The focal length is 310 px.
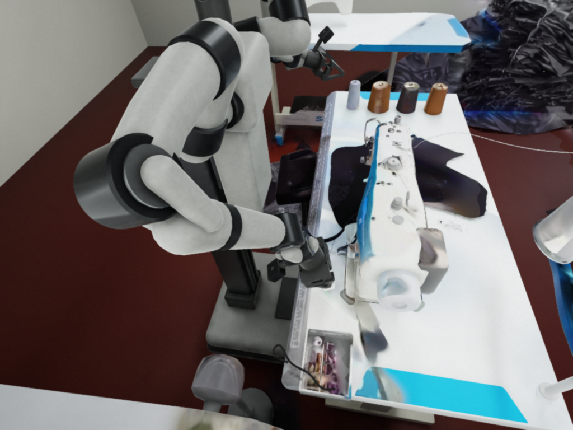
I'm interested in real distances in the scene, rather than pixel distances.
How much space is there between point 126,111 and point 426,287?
58.2 cm

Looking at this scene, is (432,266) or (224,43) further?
(432,266)

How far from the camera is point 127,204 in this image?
0.278 m

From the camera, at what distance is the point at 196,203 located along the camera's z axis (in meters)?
0.319

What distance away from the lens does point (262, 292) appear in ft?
4.700

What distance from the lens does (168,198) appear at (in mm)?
302

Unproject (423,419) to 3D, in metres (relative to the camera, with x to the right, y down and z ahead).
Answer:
(0.529, 0.788, 1.206)

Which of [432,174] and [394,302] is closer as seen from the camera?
[394,302]

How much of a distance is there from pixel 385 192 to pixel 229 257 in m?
0.639

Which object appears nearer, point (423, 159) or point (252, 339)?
point (423, 159)

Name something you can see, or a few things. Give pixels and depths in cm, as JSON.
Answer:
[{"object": "brown thread cone", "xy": [437, 94], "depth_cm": 116.5}, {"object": "black thread cone", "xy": [405, 107], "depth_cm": 122.6}, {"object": "handwheel", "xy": [404, 295], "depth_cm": 54.4}]

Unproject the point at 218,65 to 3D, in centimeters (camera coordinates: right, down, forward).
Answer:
(-8.8, -19.3, 40.6)

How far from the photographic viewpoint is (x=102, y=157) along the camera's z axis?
0.277 m

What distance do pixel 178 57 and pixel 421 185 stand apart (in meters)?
0.834

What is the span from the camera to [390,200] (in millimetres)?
664

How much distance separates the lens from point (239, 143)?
0.669 m

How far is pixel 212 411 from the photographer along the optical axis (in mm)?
801

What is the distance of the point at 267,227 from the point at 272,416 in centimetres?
113.6
